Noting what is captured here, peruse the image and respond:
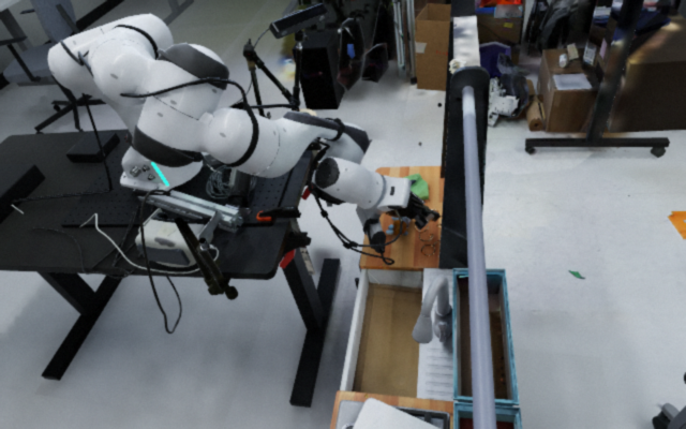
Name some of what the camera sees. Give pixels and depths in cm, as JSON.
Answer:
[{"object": "faucet", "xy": [424, 333], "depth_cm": 80.7}]

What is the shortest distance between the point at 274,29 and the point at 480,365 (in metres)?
1.015

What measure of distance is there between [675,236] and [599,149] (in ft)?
1.901

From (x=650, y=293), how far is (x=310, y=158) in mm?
1308

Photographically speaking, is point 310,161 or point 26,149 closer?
point 310,161

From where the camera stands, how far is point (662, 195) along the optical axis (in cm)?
188.0

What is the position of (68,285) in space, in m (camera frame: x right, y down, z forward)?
(-1.075, 0.279, 1.732)

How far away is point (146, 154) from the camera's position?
2.473 feet

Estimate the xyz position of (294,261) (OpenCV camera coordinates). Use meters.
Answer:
(-0.148, 0.142, 1.344)

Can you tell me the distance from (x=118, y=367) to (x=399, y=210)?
4.416 feet

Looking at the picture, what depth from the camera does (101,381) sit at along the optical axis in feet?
5.496

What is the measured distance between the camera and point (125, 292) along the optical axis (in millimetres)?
1974

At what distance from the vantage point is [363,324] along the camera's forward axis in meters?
1.104

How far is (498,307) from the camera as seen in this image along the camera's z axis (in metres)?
0.871

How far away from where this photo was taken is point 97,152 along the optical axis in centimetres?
138.1

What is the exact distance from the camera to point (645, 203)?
186.6 cm

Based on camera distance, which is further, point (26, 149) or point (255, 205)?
point (26, 149)

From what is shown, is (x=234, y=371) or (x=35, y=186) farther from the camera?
(x=234, y=371)
